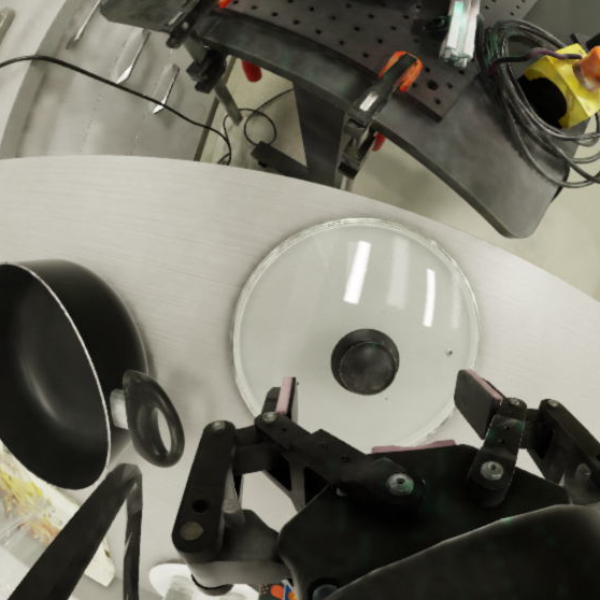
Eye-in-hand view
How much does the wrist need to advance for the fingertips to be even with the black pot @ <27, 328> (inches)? 5 inches
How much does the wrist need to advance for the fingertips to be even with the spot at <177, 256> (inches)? 5 inches
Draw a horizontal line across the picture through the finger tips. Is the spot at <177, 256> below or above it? above
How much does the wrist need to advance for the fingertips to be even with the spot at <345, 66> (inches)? 5 inches
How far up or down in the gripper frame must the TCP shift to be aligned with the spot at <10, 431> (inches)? 5 inches down
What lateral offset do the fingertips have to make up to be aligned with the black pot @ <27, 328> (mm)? 409 millimetres to the left
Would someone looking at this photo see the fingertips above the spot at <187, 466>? yes
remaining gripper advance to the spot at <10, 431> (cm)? 4 centimetres
